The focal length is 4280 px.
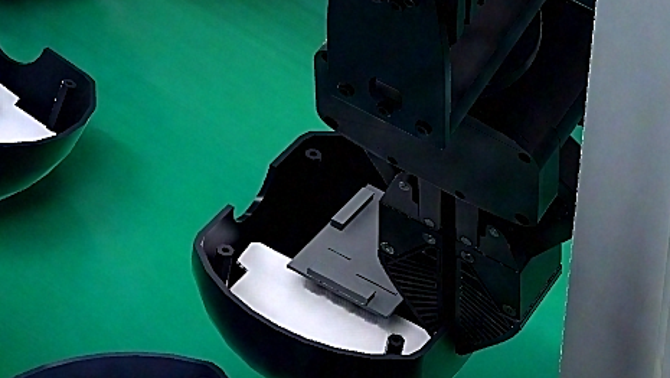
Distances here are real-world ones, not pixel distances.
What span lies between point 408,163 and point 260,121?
345mm

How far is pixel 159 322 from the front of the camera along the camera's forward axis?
1531 millimetres

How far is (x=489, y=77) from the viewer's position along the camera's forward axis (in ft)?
4.113

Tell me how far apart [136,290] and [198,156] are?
0.319 ft

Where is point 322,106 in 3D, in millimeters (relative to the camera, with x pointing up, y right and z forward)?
(25, -4, 1316)

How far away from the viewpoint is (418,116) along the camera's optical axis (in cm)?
123.9

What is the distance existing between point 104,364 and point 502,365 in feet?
0.540

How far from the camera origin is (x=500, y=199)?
1298 millimetres

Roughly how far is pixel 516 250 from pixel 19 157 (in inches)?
10.34

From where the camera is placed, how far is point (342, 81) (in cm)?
124.8

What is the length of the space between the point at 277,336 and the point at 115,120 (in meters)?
0.272

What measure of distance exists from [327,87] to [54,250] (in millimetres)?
285

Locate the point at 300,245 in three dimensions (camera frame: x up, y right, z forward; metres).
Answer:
(-0.020, -0.012, 1.481)

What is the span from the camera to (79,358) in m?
1.427

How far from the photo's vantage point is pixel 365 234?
1.456m

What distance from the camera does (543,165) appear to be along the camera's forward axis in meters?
1.274

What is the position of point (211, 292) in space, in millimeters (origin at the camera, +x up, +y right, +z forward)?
(-34, -41, 1410)

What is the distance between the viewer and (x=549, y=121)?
1274 mm
